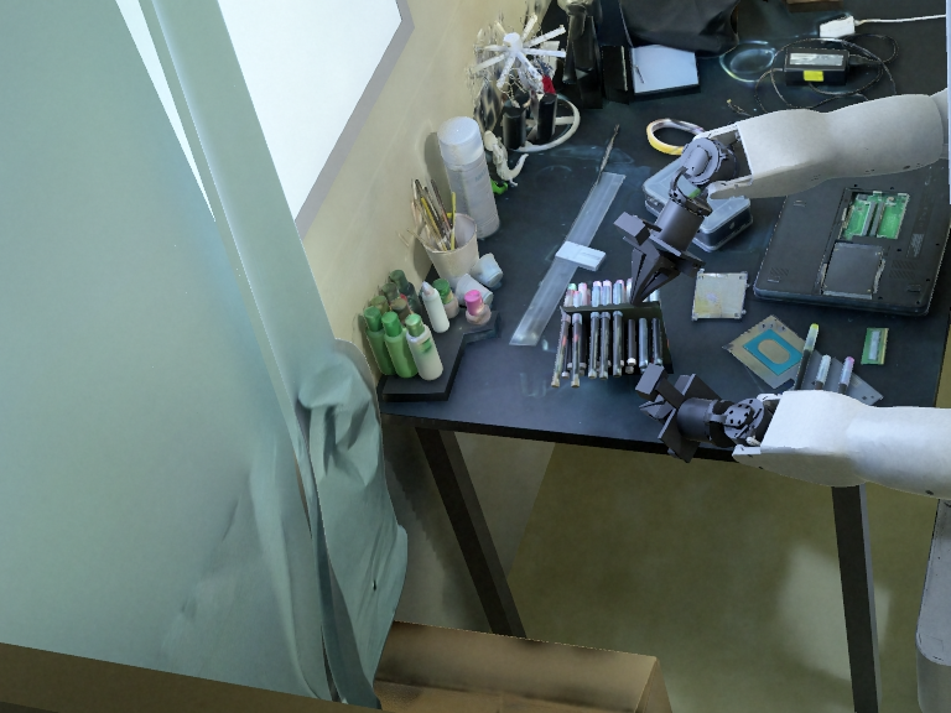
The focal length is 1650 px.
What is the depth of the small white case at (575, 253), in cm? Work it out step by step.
Actual size: about 7.5 cm
Endpoints: (559, 249), (602, 262)
Size in the image = sqrt((602 - 559)^2 + (262 - 249)^2) = 45 px
Depth = focal length * actual size / size in the image = 1650 * 7.5 / 45 = 275.0 cm
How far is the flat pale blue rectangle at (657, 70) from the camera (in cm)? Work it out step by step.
Actual size: about 11.3 cm
Endpoints: (631, 74), (697, 66)
Size in the image = sqrt((697 - 631)^2 + (74 - 66)^2) = 66 px
Depth = focal length * actual size / size in the image = 1650 * 11.3 / 66 = 282.5 cm
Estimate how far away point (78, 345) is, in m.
1.736
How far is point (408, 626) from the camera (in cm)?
260.6
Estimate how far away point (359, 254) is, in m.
2.424
